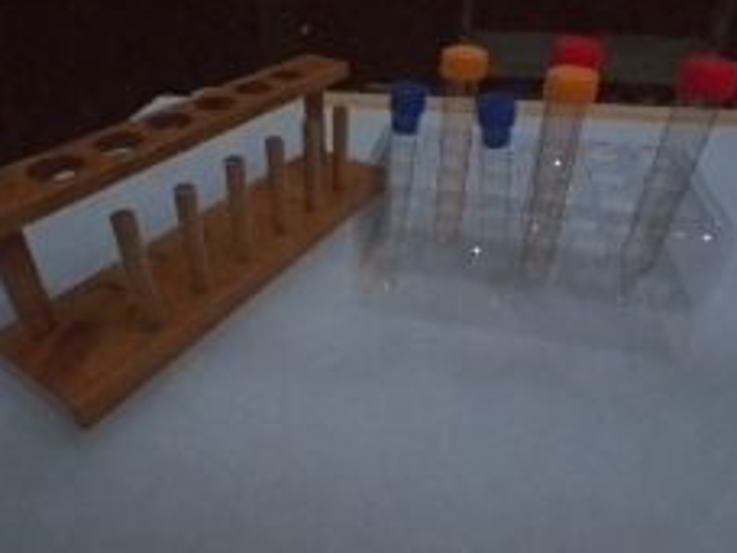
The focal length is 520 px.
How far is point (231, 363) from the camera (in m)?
0.240
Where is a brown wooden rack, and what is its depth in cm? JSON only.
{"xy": [85, 376], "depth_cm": 21.2}
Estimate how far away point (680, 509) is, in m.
0.183
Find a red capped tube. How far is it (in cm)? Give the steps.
Position in the image: (673, 143)
Opposite edges: (666, 190), (700, 97)
Size in the image = sqrt((700 - 666)^2 + (190 - 97)^2) = 99 px
Real size ≈ 4.1 cm
Depth = focal length * real size / size in the image = 520 * 4.1 / 99 = 21.5 cm
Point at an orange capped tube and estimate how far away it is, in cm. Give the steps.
Position in the image: (554, 140)
Opposite edges: (555, 177), (567, 103)
Size in the image = sqrt((567 - 555)^2 + (177 - 103)^2) = 75 px
Real size ≈ 3.3 cm
Depth = focal length * real size / size in the image = 520 * 3.3 / 75 = 22.9 cm
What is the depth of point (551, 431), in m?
0.210
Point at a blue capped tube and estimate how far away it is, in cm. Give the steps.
Position in the image: (399, 143)
Opposite edges: (396, 184), (406, 116)
Size in the image = sqrt((406 - 396)^2 + (184 - 116)^2) = 69 px
Real size ≈ 3.1 cm
Depth = focal length * real size / size in the image = 520 * 3.1 / 69 = 23.4 cm
